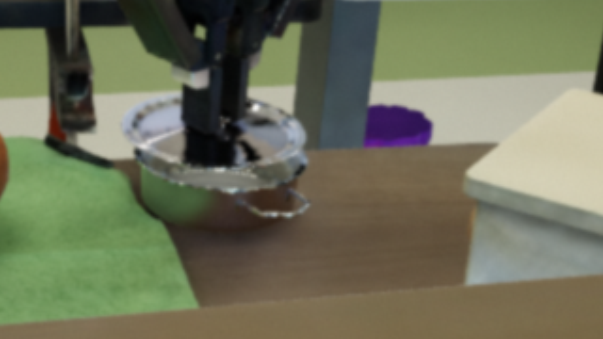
Please report the distance between the lens and the surface at (97, 16).
A: 40.9 cm
B: 86.2 cm
Answer: B
the camera and the surface at (236, 80) more than 30 cm apart?
A: Yes
B: No
Answer: A
what is distance between the surface at (590, 251) and the surface at (21, 119)
A: 972.9 cm
B: 103.6 cm
C: 218.5 cm
D: 461.1 cm
Answer: C
